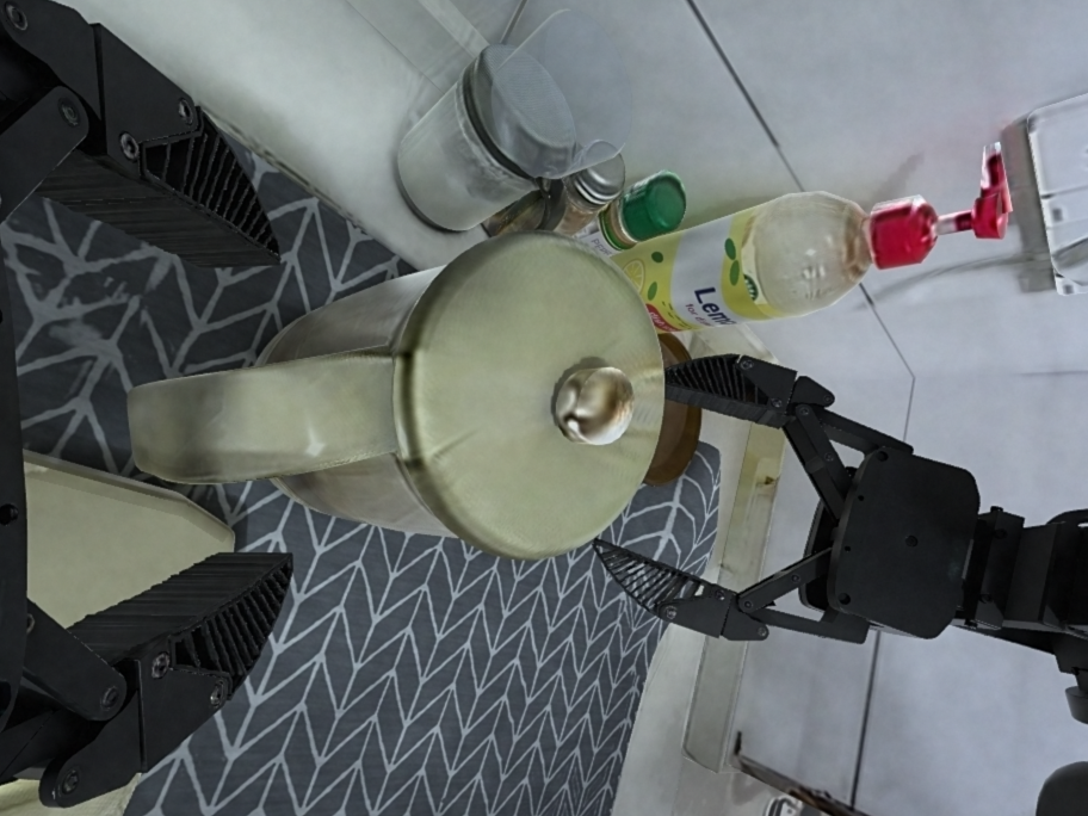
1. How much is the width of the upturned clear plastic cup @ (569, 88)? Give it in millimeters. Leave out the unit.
77
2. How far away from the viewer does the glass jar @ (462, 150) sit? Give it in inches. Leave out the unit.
12.3
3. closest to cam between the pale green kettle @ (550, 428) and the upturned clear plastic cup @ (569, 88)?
pale green kettle
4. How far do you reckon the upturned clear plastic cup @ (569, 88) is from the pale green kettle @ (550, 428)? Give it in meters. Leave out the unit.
0.181
